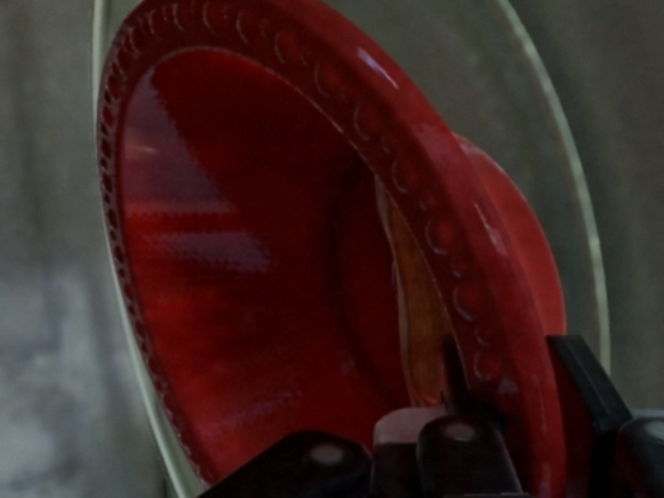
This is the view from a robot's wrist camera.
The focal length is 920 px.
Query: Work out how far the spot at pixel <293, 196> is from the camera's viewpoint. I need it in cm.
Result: Roughly 23.9cm from the viewpoint.
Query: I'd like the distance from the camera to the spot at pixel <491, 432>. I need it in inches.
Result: Around 4.9in.
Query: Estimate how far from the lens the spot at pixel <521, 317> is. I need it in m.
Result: Roughly 0.131m.
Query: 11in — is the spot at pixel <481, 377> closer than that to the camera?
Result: Yes.
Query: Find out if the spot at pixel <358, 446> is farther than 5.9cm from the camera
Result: Yes.
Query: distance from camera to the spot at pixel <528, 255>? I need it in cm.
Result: I'd say 17.9cm.
